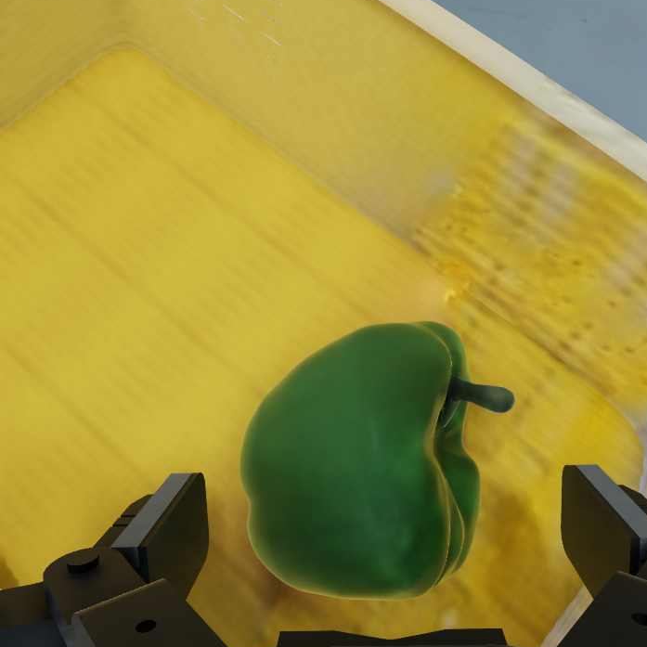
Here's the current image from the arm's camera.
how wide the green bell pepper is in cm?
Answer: 6.4 cm
